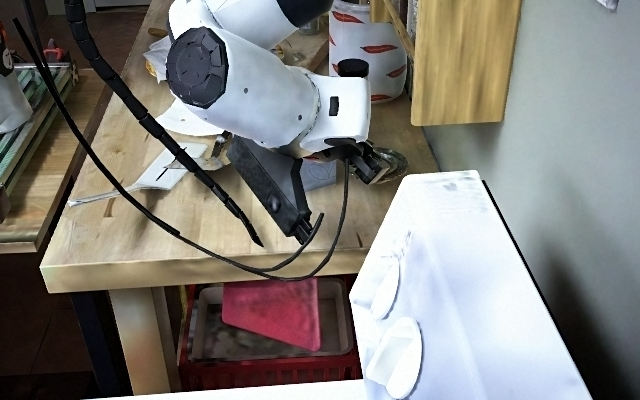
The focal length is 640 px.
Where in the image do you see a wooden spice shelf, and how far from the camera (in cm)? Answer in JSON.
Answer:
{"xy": [444, 67], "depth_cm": 63.3}

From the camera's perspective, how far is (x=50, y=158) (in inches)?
43.70

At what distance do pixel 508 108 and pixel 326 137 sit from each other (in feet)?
0.619

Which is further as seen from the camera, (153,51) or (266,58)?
(153,51)

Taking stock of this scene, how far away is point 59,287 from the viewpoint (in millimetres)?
815

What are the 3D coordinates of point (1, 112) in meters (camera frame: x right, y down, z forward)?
(-0.529, -0.145, 1.071)

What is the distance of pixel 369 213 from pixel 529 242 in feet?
0.932

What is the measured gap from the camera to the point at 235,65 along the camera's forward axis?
0.554m

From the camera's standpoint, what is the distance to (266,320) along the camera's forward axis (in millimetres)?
858

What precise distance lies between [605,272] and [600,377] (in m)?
0.084

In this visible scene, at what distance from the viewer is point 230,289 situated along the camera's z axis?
861 millimetres

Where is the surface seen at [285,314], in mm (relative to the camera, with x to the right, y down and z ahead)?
(-46, 152, 853)

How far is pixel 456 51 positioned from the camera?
625mm

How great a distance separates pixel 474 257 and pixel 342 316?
2.898 feet

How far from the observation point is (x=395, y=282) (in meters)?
0.466

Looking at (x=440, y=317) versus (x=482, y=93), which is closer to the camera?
(x=440, y=317)

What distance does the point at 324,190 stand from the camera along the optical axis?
918 mm

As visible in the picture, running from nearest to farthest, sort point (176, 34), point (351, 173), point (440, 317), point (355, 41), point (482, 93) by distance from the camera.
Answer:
point (440, 317)
point (176, 34)
point (482, 93)
point (351, 173)
point (355, 41)
